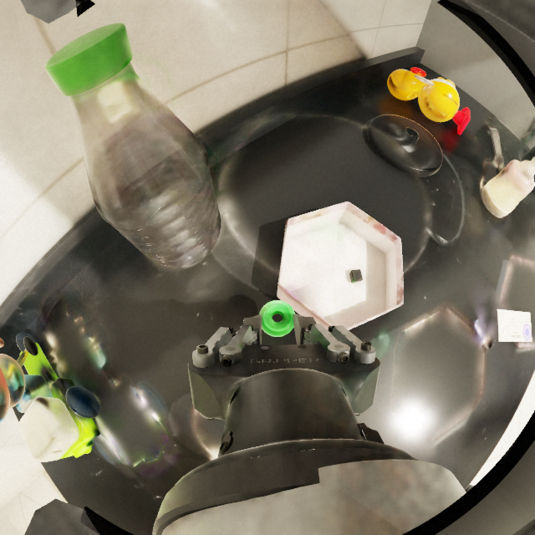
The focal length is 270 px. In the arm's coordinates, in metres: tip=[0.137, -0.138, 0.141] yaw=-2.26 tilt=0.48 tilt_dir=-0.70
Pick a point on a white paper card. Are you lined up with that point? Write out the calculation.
White paper card: at (513, 326)
Spot straight below the gripper: (275, 325)
Gap right in the picture ≈ 0.362 m
Gap up in the picture ≈ -0.031 m
Picture right, in the arm's axes = (cos(yaw), sin(yaw)) = (cos(-2.26), sin(-2.26)) = (-0.636, -0.772)
Picture up, in the arm's axes = (-sin(yaw), cos(yaw)) = (0.772, -0.636)
Move = gap right · picture right + gap up · picture up = 0.362 · (-0.636, -0.772) + (-0.031) · (0.772, -0.636) = (-0.254, -0.260) m
Target = tip + move = (0.137, -0.138) + (-0.254, -0.260) = (-0.117, -0.398) m
Length of the move = √((-0.254)² + (-0.260)²) = 0.363 m
Lined up (within 0.02 m)? 0.363 ≥ 0.02, so no
